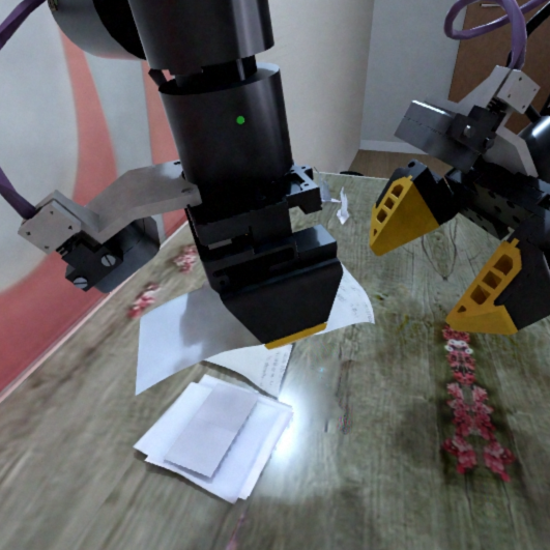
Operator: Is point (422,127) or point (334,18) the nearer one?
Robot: Point (422,127) is nearer the lens.
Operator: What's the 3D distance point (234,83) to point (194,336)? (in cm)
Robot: Somewhere around 14.2 cm.
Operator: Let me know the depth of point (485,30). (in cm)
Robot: Close to 32.1 cm.
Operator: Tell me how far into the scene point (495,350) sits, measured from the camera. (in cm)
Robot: I'd estimate 41.8 cm.
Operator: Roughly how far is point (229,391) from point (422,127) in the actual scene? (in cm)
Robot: The distance is about 25.8 cm.
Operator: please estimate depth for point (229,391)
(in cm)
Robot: That's 37.0 cm.
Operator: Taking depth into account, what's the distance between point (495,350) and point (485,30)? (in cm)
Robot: Roughly 28.9 cm in a straight line.
